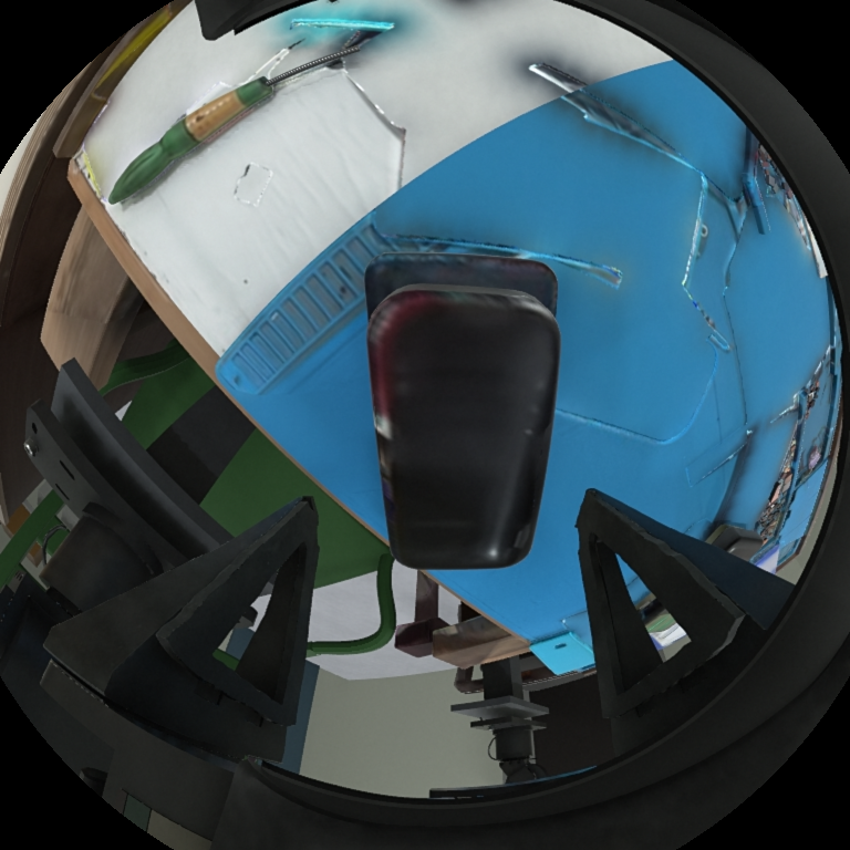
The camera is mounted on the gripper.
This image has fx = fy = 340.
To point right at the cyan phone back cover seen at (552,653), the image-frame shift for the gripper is down.
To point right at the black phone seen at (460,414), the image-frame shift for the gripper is up.
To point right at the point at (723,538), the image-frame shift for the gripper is down.
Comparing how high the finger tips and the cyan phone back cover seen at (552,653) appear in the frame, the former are higher.
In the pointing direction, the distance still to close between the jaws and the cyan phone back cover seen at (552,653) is 49 millimetres.
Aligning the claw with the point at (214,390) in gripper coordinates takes 197 millimetres left and 34 millimetres down.
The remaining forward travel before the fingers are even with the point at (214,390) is 165 millimetres.
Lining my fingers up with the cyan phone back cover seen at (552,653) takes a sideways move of 122 millimetres right.
